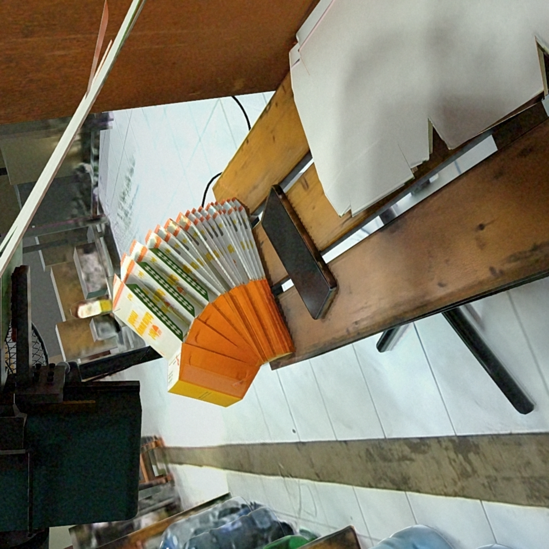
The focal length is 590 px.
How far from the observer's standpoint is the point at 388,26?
1.540 feet

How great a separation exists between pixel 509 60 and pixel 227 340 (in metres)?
0.515

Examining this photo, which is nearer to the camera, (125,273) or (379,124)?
(379,124)

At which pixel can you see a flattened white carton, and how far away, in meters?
(306,30), 0.581 meters

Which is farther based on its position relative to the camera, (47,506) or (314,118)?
(314,118)

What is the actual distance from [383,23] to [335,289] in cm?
29.4

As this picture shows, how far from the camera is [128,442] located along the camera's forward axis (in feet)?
1.168

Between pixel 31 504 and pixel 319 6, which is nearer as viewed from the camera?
pixel 31 504

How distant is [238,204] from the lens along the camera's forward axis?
0.869m

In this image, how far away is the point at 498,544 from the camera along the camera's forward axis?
1224mm

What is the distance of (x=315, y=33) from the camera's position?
56.7 centimetres

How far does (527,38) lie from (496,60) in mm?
27

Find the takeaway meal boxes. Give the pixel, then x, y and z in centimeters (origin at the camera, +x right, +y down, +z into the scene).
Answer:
(198, 364), at (-10.0, 11.9, 77.2)

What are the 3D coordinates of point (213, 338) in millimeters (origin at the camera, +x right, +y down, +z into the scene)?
(-81, 85, 783)

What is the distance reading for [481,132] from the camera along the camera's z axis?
0.421m

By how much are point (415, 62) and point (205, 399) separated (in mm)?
557

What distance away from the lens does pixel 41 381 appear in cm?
34.9

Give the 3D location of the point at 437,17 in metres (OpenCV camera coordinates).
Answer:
(0.117, -0.183, 0.420)

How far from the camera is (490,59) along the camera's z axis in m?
0.387
